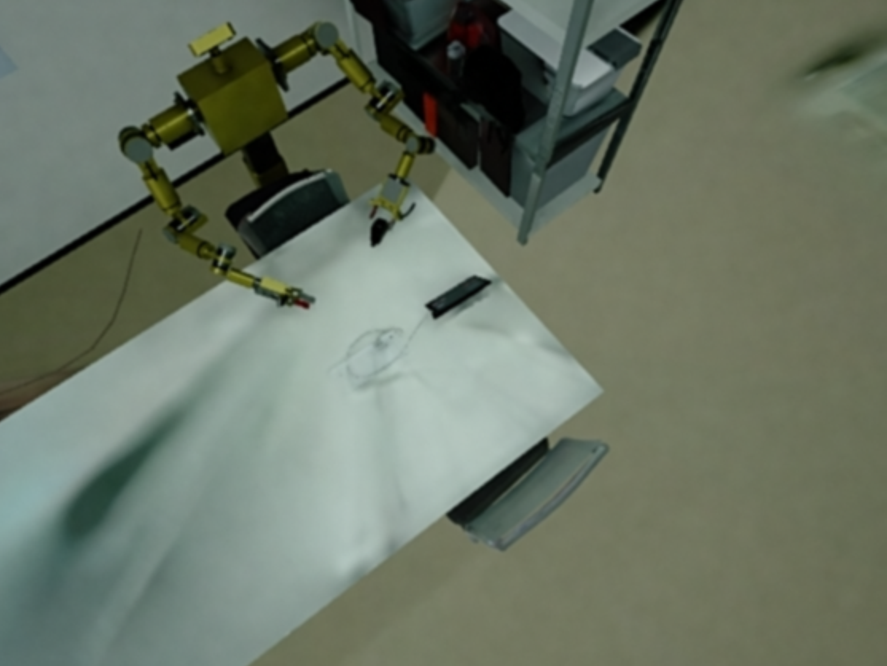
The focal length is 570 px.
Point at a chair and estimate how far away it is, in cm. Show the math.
Position in the image: (261, 222)
Edges: (239, 235), (338, 173)
Apparent size = √((338 − 239)² + (235 − 173)²) = 117 px
Real size ≈ 47.2 cm
Distance from the camera = focal length × real size / apparent size = 570 × 47.2 / 117 = 229.9 cm
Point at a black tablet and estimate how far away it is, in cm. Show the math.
Position in the image: (445, 305)
Edges: (430, 312), (482, 278)
Apparent size = √((482 − 430)² + (312 − 278)²) = 62 px
Real size ≈ 22.9 cm
Distance from the camera = focal length × real size / apparent size = 570 × 22.9 / 62 = 210.5 cm
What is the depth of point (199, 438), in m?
2.007
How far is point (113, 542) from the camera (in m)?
1.882
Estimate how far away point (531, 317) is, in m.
2.080
